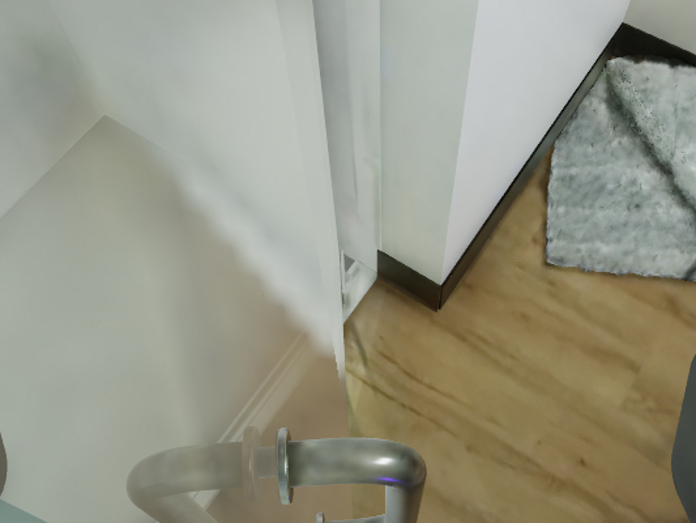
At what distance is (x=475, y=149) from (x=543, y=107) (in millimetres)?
363

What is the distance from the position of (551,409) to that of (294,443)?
4.116ft

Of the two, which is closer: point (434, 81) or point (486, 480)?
point (434, 81)

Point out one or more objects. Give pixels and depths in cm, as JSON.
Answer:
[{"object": "grey mat", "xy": [688, 212], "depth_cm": 168.5}]

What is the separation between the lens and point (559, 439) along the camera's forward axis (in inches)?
58.44

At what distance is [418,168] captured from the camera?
1.24m

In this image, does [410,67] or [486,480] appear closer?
[410,67]

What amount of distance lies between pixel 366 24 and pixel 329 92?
7.77 inches

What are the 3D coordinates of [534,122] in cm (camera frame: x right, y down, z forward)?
(35.0, -26.1, 151.8)

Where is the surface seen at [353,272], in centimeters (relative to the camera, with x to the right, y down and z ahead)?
(1.1, 2.2, 165.2)

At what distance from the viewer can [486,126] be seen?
1.21m

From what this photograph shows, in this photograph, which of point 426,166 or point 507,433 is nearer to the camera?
point 426,166

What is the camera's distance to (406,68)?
3.503 ft

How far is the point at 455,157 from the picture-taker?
1162 mm

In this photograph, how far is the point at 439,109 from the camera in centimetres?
109.4

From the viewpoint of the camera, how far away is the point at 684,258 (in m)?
1.64

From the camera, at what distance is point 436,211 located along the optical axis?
131.4 centimetres

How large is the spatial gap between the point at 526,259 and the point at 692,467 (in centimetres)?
159.5
